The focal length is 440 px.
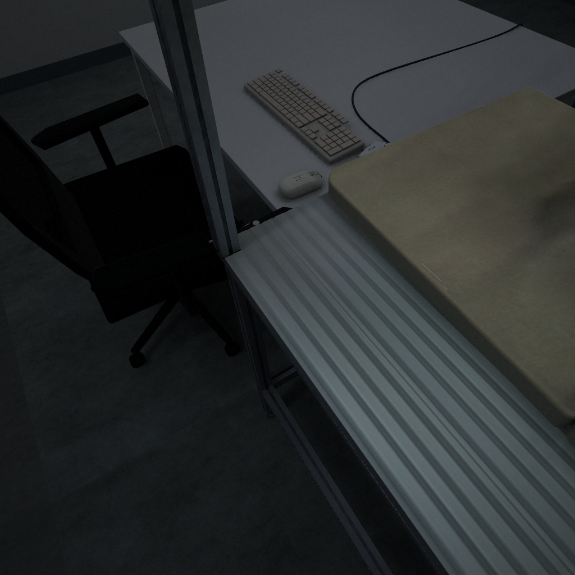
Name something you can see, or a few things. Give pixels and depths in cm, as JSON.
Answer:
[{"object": "keyboard", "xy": [336, 137], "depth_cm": 115.8}, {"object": "mouse", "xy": [301, 182], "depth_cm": 104.5}]

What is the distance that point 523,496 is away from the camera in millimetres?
557

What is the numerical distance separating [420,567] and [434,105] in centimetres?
132.3

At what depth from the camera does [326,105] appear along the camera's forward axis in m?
1.246

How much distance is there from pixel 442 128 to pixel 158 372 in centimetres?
127.4

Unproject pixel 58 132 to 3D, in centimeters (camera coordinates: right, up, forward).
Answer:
(-75.7, 51.1, 143.9)

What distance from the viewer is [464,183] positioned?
0.861 metres

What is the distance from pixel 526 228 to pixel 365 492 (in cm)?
96.0

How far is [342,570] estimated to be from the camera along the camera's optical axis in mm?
1237

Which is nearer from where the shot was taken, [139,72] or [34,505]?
[34,505]

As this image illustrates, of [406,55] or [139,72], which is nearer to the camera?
[406,55]

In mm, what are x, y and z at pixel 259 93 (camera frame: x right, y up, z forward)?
(-87, 593, 1332)

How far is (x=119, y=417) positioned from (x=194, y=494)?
401 mm

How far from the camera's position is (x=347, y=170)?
90.8cm

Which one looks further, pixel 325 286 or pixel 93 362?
pixel 93 362

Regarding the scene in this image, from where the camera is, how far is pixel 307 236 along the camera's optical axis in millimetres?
863

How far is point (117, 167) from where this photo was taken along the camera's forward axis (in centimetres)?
166.3

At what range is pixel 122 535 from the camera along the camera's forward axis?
132.4cm
